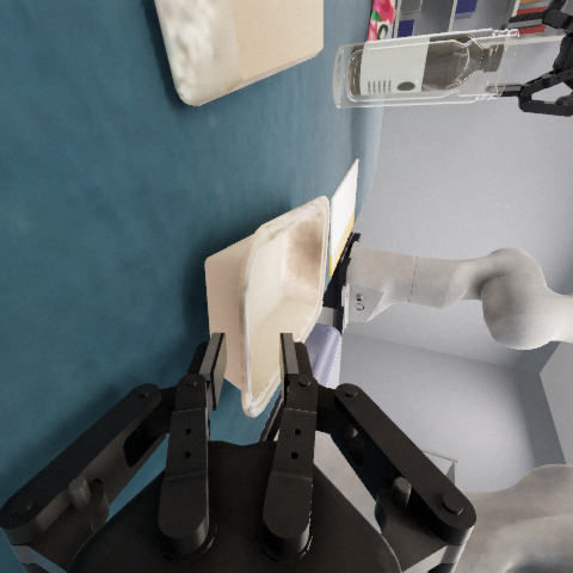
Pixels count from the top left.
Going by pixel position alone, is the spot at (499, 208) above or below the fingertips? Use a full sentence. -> The spot at (499, 208) appears above the fingertips in the picture.
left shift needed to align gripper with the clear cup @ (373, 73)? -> No
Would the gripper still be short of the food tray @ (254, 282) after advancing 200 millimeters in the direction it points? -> No
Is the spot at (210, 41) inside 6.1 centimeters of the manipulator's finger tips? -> No
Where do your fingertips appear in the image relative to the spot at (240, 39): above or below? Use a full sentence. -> The fingertips appear below the spot at (240, 39) in the image.
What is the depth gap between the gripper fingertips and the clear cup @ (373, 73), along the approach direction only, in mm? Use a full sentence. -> To be level with the clear cup @ (373, 73), the gripper must still advance 286 millimeters.
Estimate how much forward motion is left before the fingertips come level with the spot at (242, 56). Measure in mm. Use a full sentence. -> The approach-axis offset between the TCP and the spot at (242, 56) is 18 millimeters.
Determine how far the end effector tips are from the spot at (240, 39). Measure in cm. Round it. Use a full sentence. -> From the end effector fingertips to the spot at (240, 39) it is 15 centimeters.
